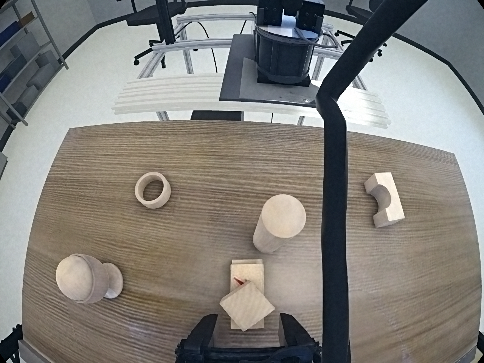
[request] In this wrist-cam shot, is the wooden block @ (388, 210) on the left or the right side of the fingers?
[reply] right
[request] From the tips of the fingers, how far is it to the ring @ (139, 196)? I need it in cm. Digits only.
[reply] 17.6
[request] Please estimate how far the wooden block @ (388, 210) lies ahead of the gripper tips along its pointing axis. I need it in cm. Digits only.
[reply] 3.6
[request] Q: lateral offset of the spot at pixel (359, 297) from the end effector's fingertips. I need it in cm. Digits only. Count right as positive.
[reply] 12.6
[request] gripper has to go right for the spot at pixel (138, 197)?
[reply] No.
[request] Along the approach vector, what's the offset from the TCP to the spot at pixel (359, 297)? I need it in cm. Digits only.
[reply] 3.2
